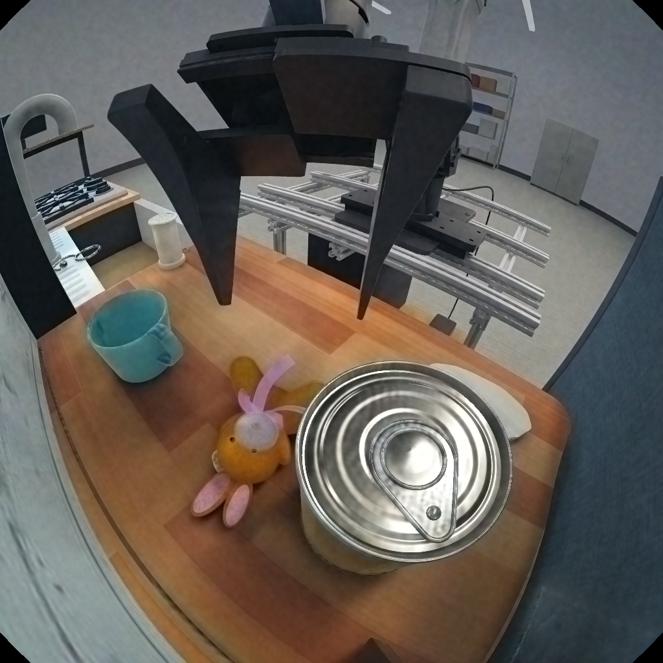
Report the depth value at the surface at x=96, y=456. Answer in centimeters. ~13.3 centimeters.
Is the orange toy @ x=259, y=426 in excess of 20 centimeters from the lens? No.
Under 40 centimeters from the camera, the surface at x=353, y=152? Yes.
